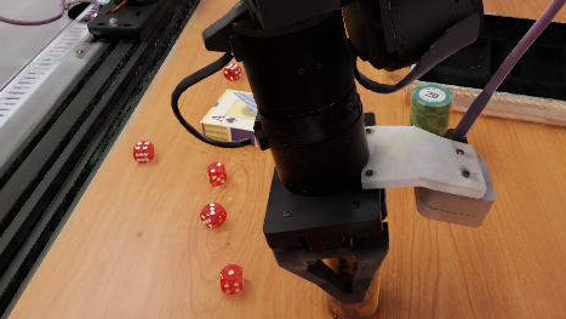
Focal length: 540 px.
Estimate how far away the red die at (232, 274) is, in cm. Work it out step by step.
True size ≈ 2.2 cm
Opposite edges: (232, 264), (232, 294)
Apparent size = 294 − 264 = 30 px
Depth = focal length × true size / apparent size = 540 × 2.2 / 30 = 39.6 cm
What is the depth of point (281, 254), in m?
0.309
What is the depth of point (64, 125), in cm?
57.2
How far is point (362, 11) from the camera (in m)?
0.273
